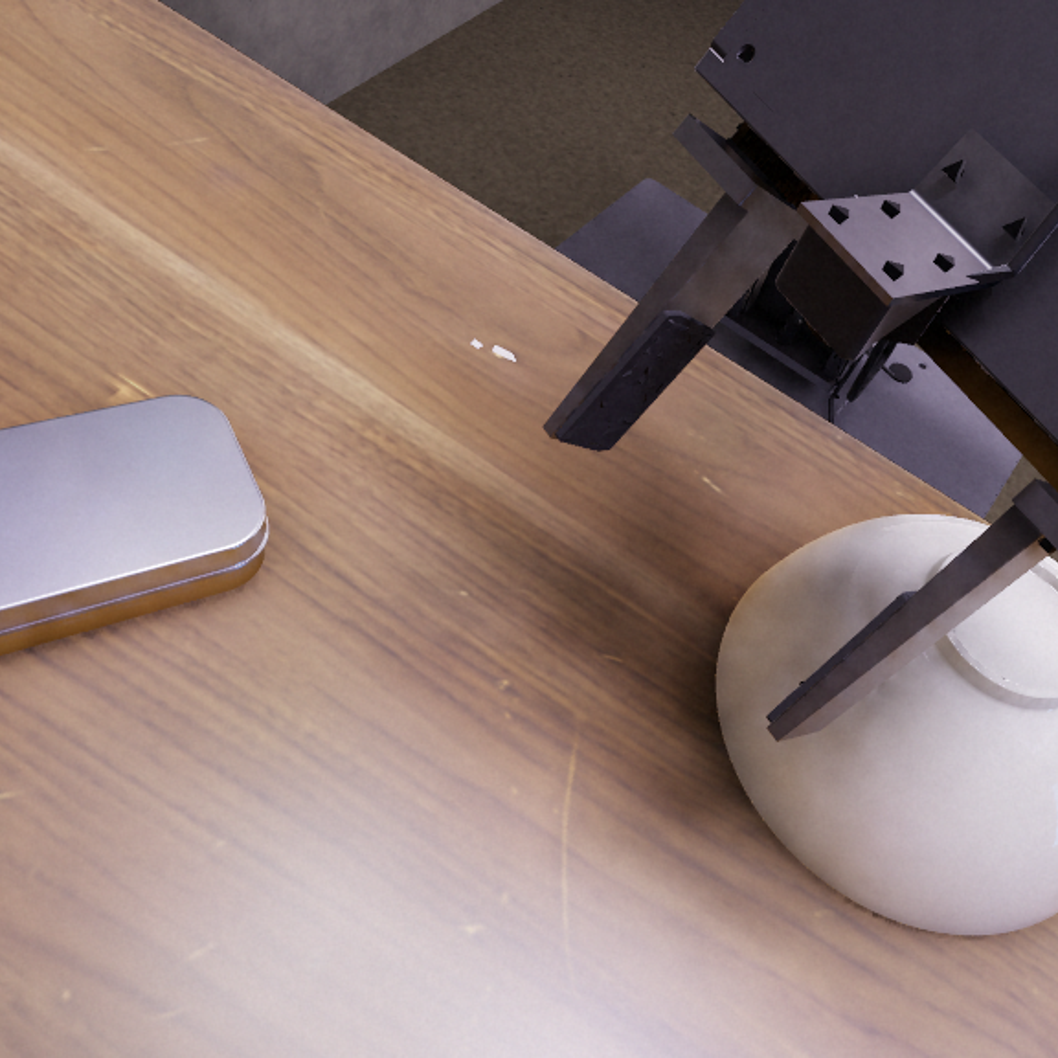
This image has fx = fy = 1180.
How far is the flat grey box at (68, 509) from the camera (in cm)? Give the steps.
Actual size ~ 6.3 cm
Edges: (45, 420), (100, 628)
Apparent size = sqrt((100 - 45)**2 + (628 - 420)**2) = 215 px
Depth = focal length * actual size / apparent size = 1180 * 6.3 / 215 = 34.6 cm
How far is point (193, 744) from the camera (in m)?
0.322
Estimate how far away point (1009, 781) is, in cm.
32.3
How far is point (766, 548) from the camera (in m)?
0.415
